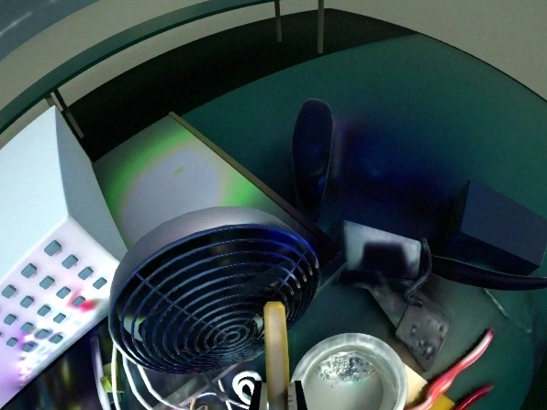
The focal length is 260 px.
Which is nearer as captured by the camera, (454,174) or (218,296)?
(218,296)

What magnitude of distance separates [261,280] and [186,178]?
20.6 centimetres

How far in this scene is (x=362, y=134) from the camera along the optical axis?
0.47 m

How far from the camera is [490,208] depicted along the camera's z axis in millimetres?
281

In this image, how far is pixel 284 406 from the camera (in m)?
0.12

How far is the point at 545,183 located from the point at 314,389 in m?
0.65

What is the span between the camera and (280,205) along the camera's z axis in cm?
26.7

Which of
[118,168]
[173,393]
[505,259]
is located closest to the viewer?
[173,393]

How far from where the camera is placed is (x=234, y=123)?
1.693 feet

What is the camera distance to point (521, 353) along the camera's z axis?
199 mm

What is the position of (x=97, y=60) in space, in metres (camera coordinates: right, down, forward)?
(-1.057, -0.889, 1.189)

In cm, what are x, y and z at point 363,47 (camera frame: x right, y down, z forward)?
(31.7, -57.1, 79.4)

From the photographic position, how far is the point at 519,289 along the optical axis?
192 mm

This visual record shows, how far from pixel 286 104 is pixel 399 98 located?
277mm

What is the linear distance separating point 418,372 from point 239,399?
0.20 metres

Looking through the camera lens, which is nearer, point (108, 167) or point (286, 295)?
point (286, 295)

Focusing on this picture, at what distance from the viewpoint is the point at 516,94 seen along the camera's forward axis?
64.4 centimetres

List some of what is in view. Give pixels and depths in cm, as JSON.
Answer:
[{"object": "dark blue box", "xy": [500, 240], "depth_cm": 25.0}, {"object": "small black fan", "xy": [162, 322], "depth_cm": 12.8}]
